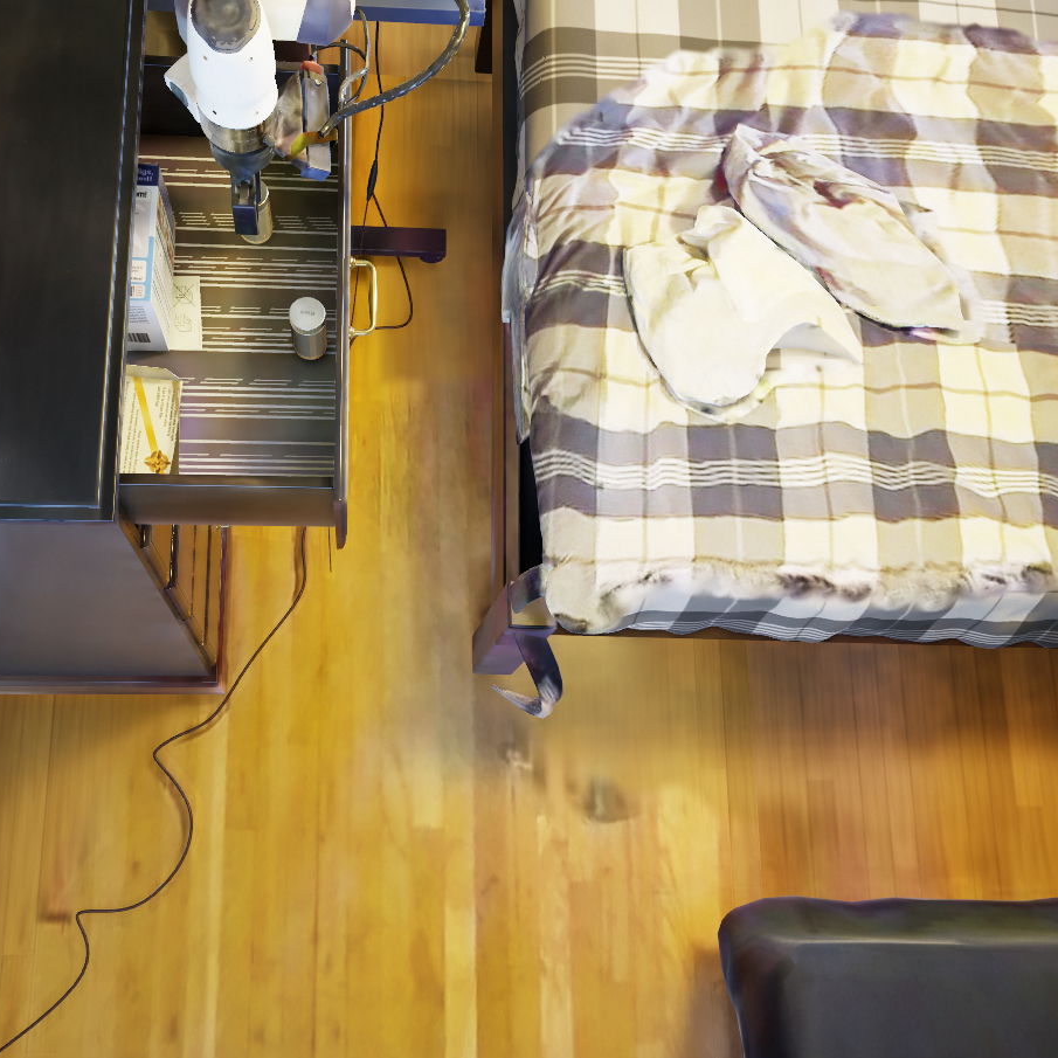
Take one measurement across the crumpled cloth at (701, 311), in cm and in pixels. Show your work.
Physical size: about 31.7 cm
Endpoints: (639, 333), (811, 275)
Size in the image = sqrt((811 - 639)^2 + (333 - 275)^2) = 182 px
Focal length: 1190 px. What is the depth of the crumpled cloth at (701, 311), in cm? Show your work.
Depth = focal length * physical size / size in the image = 1190 * 31.7 / 182 = 207.3 cm
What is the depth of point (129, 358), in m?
1.517
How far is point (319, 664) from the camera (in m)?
2.446
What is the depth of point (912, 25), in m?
2.212
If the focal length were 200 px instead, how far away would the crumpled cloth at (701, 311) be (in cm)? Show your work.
Depth = focal length * physical size / size in the image = 200 * 31.7 / 182 = 34.8 cm
